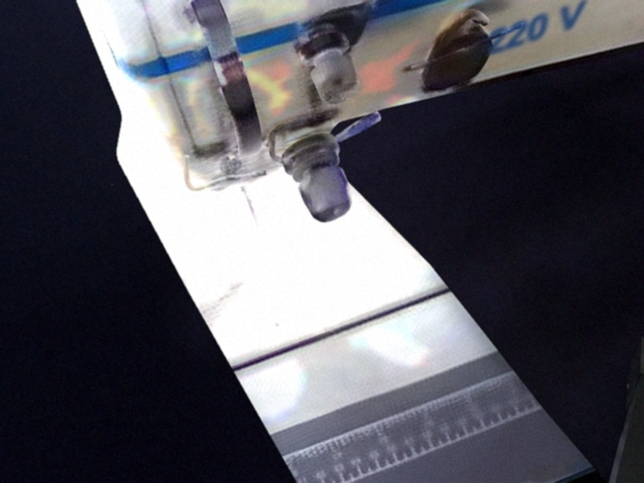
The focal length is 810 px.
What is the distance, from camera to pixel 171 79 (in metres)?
0.282

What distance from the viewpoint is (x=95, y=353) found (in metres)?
0.449

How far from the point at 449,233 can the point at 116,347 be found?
0.646 feet

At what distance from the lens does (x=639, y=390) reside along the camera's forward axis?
1.109 feet

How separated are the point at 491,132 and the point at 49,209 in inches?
10.58

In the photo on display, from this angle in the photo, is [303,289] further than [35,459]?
Yes

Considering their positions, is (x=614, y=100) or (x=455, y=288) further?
(x=614, y=100)

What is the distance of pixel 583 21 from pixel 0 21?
0.394m

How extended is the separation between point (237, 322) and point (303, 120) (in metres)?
0.165

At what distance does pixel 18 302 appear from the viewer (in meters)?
0.458

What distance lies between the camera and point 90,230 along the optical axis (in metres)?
0.480

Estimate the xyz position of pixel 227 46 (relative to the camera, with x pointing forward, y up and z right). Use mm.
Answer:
(249, 60, -29)

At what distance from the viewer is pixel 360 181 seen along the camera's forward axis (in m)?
0.481

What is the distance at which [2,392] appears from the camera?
0.434m

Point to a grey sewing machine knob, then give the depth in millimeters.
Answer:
(307, 166), 345 millimeters

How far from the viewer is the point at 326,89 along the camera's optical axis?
0.892 feet

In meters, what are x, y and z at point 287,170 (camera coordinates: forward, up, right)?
(0.353, 0.031, -0.015)

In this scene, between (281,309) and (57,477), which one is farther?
(281,309)
